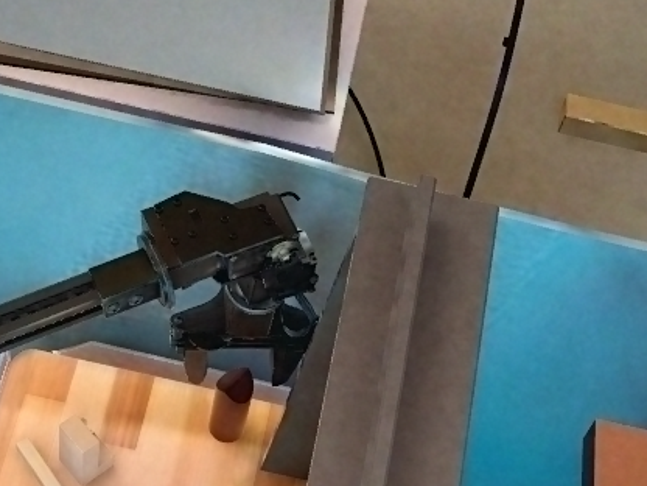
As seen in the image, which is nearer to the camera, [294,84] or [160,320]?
[294,84]

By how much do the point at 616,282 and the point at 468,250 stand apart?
316 millimetres

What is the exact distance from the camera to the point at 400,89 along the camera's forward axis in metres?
2.074

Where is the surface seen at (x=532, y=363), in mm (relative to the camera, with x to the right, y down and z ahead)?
(162, 93, 1201)

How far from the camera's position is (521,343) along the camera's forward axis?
1186 mm

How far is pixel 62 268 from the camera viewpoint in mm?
1200

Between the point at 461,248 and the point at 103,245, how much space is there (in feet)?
1.360

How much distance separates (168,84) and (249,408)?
0.825ft

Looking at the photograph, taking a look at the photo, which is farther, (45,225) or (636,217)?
(636,217)

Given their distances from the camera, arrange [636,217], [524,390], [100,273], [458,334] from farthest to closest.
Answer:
[636,217]
[524,390]
[100,273]
[458,334]

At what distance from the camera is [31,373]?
1.163 meters

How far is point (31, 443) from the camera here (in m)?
1.121

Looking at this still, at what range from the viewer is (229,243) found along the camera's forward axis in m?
0.923

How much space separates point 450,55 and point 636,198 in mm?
320

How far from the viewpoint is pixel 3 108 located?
108.3 cm

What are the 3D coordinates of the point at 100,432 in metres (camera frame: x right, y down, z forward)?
(-0.165, 0.140, 1.145)

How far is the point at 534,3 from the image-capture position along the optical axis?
2.196 meters

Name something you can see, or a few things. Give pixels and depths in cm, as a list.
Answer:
- wooden block [86, 455]: 107.9 cm
- dark red cylinder [234, 399]: 109.8 cm
